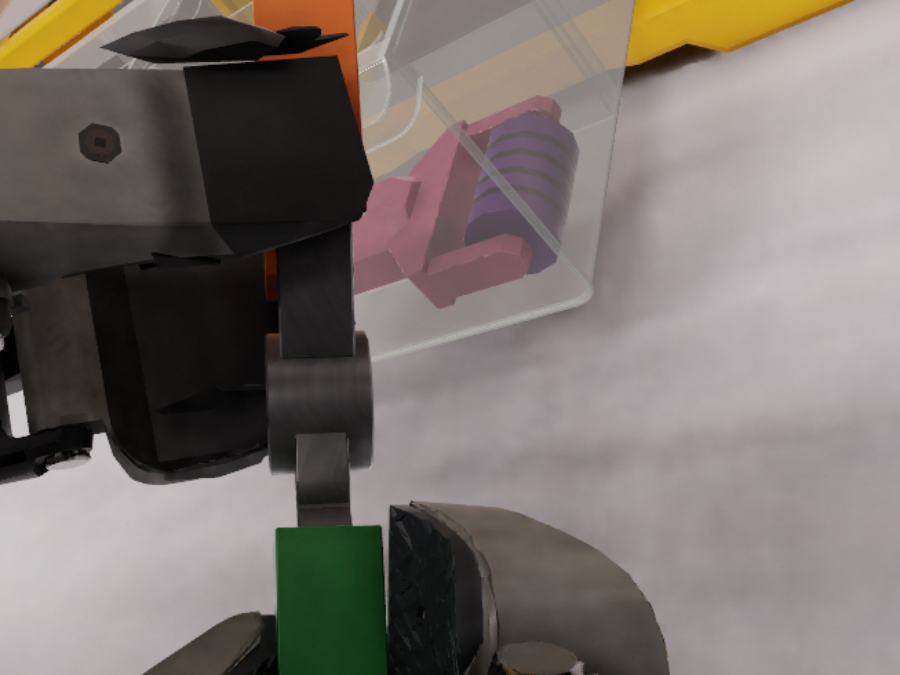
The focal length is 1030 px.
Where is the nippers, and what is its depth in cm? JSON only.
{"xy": [339, 411], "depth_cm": 13.4}
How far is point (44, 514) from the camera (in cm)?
40.4
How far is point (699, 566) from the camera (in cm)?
20.3
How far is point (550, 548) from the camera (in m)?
0.10
